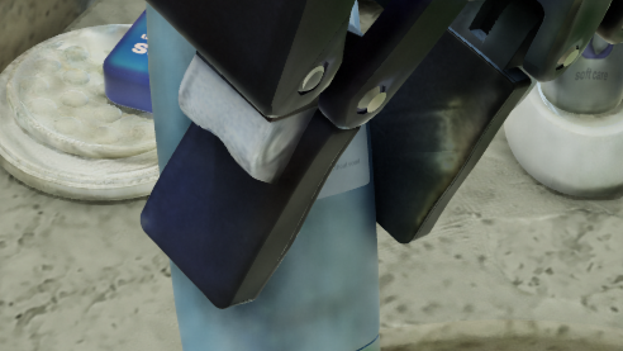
Q1. From where this photo was taken, how far away is pixel x=355, y=248?
A1. Roughly 24.9 centimetres

Q2. Need depth of the white round charger at x=585, y=152 from the camera.
A2. Roughly 48.0 centimetres

Q3. Pixel x=258, y=147 is how far from the camera?
A3. Roughly 19.6 centimetres

Q4. Does pixel x=255, y=318 sit beyond the 33 centimetres mark from the camera? Write 1 for yes and 0 for no.
A4. 0

Q5. Is pixel x=571, y=36 less than 16 centimetres away from where the picture was taken? Write 1 for yes and 0 for no.
A5. 0

Q6. Between pixel x=518, y=47 and pixel x=61, y=71, which is further from where the shot was taken?
A6. Pixel x=61, y=71

Q7. Tell me the distance from the viewpoint to pixel x=25, y=51.
A7. Roughly 53.5 centimetres

Q8. Now find how far pixel x=255, y=318 is from the white round charger at x=585, y=152.
A8. Roughly 26.9 centimetres

